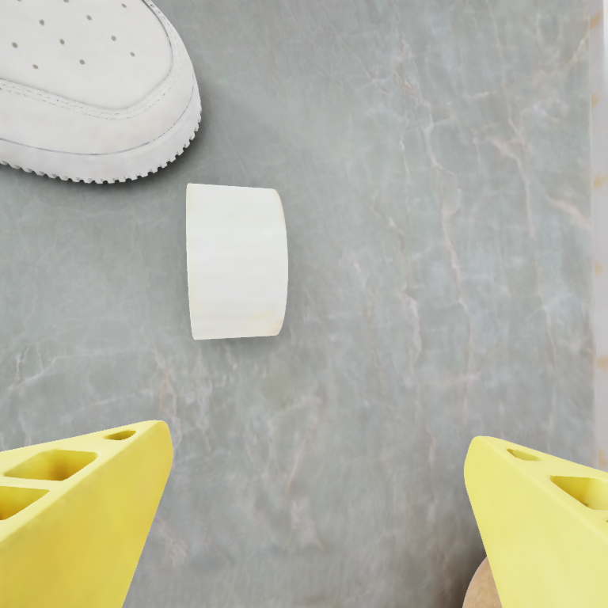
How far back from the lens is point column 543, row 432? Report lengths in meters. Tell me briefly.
0.233 meters, roughly.
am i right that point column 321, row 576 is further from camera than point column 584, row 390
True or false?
false
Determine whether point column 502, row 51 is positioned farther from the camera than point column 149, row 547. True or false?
true
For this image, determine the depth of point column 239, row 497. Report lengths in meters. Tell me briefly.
I'd say 0.179 meters.
